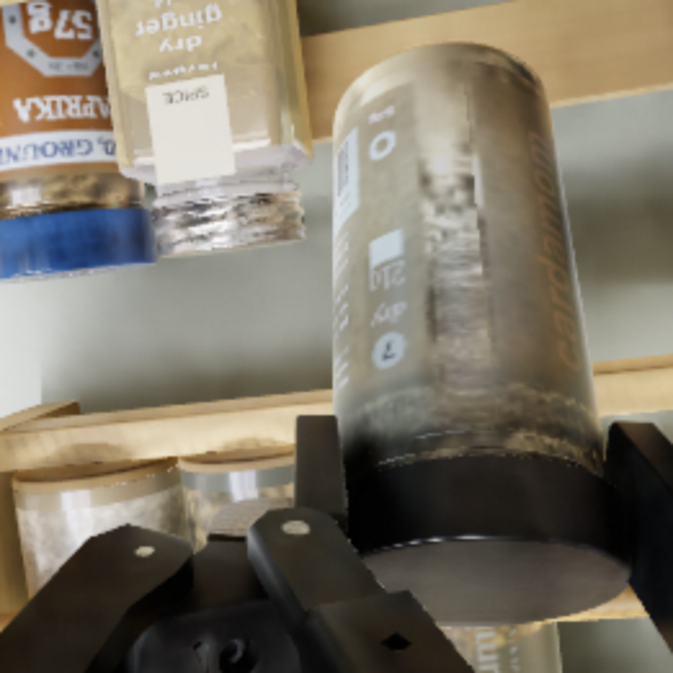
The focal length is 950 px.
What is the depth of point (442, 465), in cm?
14.4
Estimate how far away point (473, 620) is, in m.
0.175
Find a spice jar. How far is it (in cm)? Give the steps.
Position in the image: (465, 220)
Opposite edges: (333, 264), (574, 257)
Size in pixels = √((574 - 333)² + (264 - 257)²) = 241 px
Physical size ≈ 4.5 cm
Distance from the camera = focal length × physical size / size in pixels = 950 × 4.5 / 241 = 17.7 cm
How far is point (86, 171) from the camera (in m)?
0.241
